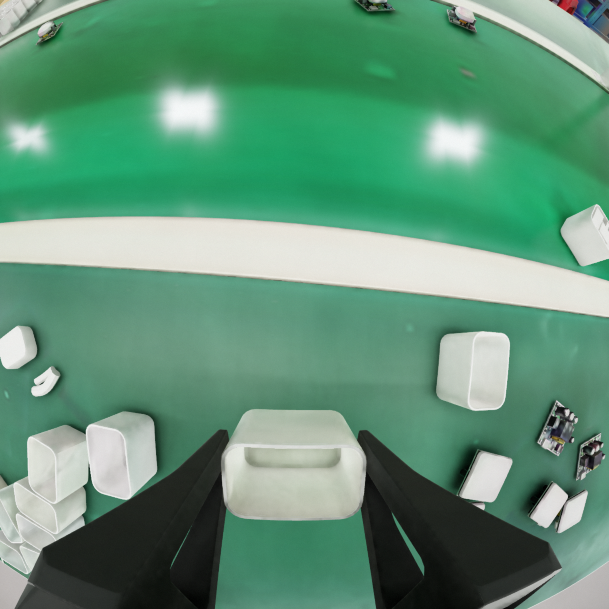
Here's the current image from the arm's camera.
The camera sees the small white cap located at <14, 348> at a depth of 16.2 cm.
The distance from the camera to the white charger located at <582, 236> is 19.0 cm.
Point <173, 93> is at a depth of 21.2 cm.
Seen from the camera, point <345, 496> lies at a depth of 9.7 cm.
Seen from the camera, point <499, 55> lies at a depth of 24.6 cm.
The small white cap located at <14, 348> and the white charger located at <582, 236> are 47.7 cm apart.
